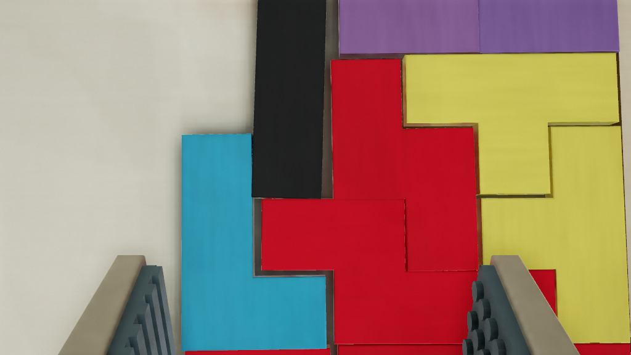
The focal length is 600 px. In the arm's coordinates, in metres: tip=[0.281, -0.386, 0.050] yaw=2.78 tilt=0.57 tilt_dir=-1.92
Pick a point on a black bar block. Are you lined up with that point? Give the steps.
Black bar block: at (284, 55)
Going straight down, the gripper lands at: (317, 281)
Error right in the image ≈ -0.007 m
Error up in the image ≈ 0.047 m
Image right, in the arm's axes = (cos(yaw), sin(yaw)) = (cos(2.78), sin(2.78)) = (-0.935, 0.354)
Image up, in the arm's axes = (-sin(yaw), cos(yaw)) = (-0.354, -0.935)
Move = error right × image right + error up × image up = -0.007 × (-0.935, 0.354) + 0.047 × (-0.354, -0.935) = (-0.010, -0.046) m
Goal = tip + move = (0.281, -0.386) + (-0.010, -0.046) = (0.271, -0.432) m
Distance to move = √((-0.010)² + (-0.046)²) = 0.047 m
Lined up (within 0.02 m)? 0.047 ≥ 0.02, so no
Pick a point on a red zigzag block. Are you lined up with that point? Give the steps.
Red zigzag block: at (446, 297)
Going straight down, the gripper lands at: (317, 281)
Error right in the image ≈ 0.027 m
Error up in the image ≈ -0.003 m
Image right, in the arm's axes = (cos(yaw), sin(yaw)) = (cos(2.78), sin(2.78)) = (-0.935, 0.354)
Image up, in the arm's axes = (-sin(yaw), cos(yaw)) = (-0.354, -0.935)
Move = error right × image right + error up × image up = 0.027 × (-0.935, 0.354) + (-0.003) × (-0.354, -0.935) = (-0.024, 0.012) m
Goal = tip + move = (0.281, -0.386) + (-0.024, 0.012) = (0.257, -0.374) m
Distance to move = √((-0.024)² + 0.012²) = 0.027 m
Lined up (within 0.02 m)? 0.027 ≥ 0.02, so no
